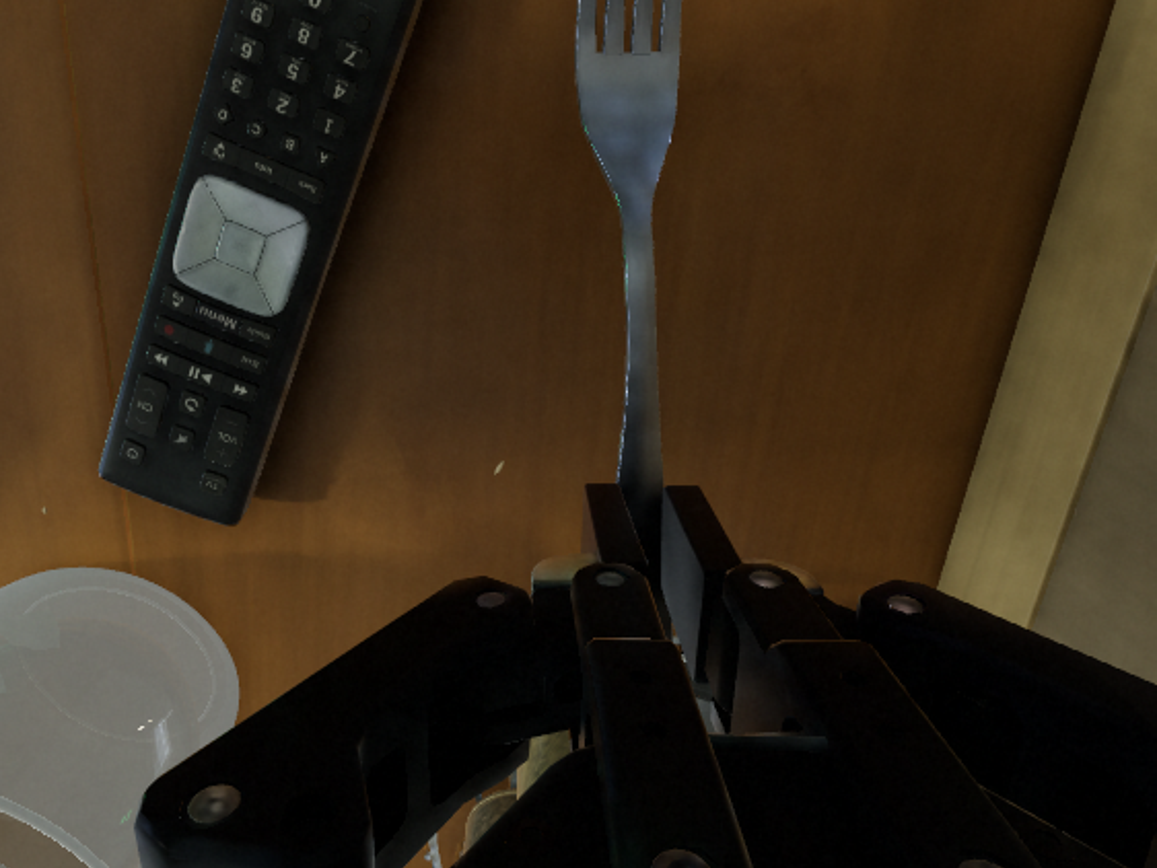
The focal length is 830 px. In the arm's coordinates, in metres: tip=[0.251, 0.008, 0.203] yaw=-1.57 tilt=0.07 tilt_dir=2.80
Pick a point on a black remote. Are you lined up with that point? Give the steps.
Black remote: at (262, 258)
Where the gripper would land: (595, 359)
Offset right in the image ≈ -0.102 m
Offset up in the image ≈ 0.038 m
Image right, in the arm's axes = (cos(yaw), sin(yaw)) = (cos(-1.57), sin(-1.57)) = (0.001, -1.000)
Image up, in the arm's axes = (-sin(yaw), cos(yaw)) = (1.000, 0.001)
Move = offset right × image right + offset up × image up = -0.102 × (0.001, -1.000) + 0.038 × (1.000, 0.001) = (0.038, 0.102) m
Goal = tip + move = (0.251, 0.008) + (0.038, 0.102) = (0.289, 0.110) m
Length of the move = √(0.038² + 0.102²) = 0.109 m
Lined up (within 0.02 m)? 0.109 ≥ 0.02, so no
